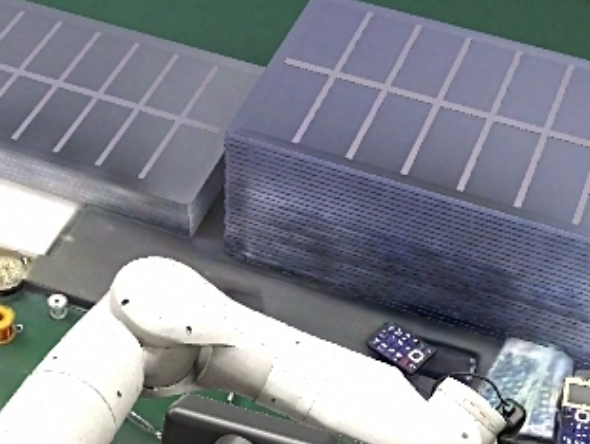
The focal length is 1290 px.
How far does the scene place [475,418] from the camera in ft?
4.05

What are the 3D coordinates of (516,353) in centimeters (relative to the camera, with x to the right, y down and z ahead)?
(27.8, 16.5, 161.2)

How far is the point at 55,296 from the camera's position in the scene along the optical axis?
167.1 cm

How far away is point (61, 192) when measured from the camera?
1.79m

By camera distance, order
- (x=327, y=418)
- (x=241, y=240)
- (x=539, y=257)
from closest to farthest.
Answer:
(x=327, y=418)
(x=539, y=257)
(x=241, y=240)

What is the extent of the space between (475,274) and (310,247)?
21.8 centimetres

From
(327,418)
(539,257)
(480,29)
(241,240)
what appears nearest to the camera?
(327,418)

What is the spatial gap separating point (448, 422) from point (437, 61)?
2.073 ft

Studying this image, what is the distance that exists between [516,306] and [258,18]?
788mm

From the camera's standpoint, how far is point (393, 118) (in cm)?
161.9

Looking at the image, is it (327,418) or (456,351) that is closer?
(327,418)

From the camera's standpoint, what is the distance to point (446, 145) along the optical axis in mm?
1588

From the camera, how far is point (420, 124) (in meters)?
1.61

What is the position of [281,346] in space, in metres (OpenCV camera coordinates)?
(-0.013, 0.118, 1.219)

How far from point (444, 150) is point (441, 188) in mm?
70

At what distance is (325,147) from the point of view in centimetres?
157.5

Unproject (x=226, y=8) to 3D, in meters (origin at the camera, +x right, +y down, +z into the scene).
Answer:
(-0.115, -0.358, 2.170)

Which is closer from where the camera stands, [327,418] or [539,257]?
[327,418]

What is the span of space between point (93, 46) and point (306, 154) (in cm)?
52.2

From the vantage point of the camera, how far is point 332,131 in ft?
5.24

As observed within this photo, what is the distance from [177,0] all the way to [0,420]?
4.101 ft

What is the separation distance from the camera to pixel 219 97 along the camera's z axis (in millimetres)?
1866
